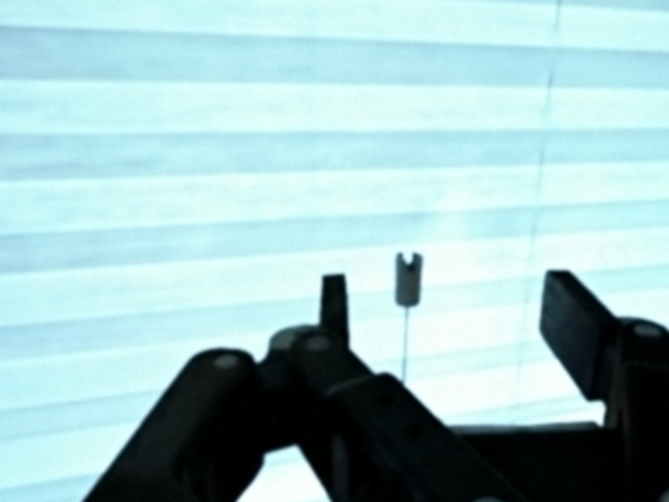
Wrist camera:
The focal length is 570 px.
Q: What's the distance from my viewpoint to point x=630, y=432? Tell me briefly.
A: Maybe 84 mm.
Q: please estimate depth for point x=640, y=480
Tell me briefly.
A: Somewhere near 74 mm.
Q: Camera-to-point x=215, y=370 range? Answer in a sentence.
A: That's 111 mm.
